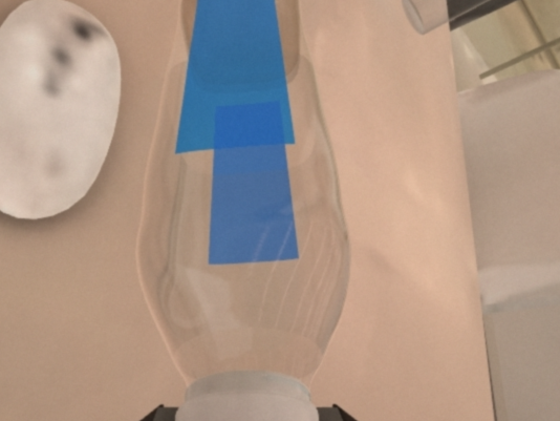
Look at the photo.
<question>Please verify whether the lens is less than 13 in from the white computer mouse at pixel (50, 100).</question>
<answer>Yes.</answer>
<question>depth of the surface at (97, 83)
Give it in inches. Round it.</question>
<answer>8 in.</answer>
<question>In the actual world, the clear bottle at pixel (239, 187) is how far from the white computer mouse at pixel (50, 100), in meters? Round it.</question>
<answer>0.12 m.</answer>
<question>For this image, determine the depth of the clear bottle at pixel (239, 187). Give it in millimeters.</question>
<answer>107 mm.</answer>
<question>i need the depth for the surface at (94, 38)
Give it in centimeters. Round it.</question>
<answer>21 cm.</answer>
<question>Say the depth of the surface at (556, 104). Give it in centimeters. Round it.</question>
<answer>82 cm.</answer>
